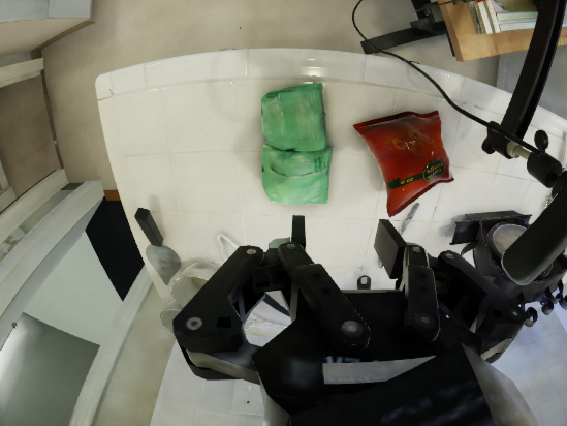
how far away is the green packet near (285, 156) from the camera in this shot about 352 mm
how far away is the red snack bag near (408, 149) from the camera in this shot about 284 mm
how far away is the point at (433, 417) from the camera in this shot about 28 mm
how far away is the point at (493, 137) from the camera in this shot about 201 mm
how far away is the point at (181, 356) from the camera in this shot about 556 mm
how far away is the point at (154, 307) from the camera in this shot about 685 mm
